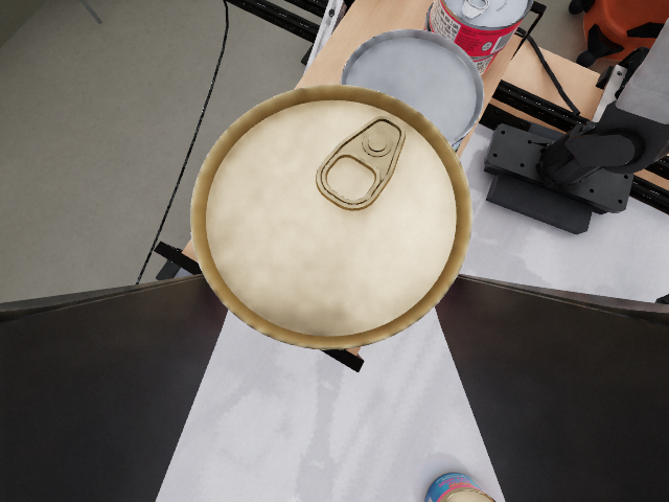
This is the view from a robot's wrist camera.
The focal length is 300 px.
* **the gold can at x=438, y=142 vs the can at x=478, y=41 closest:** The gold can
* **breadth of the gold can at x=438, y=142:** 0.085 m
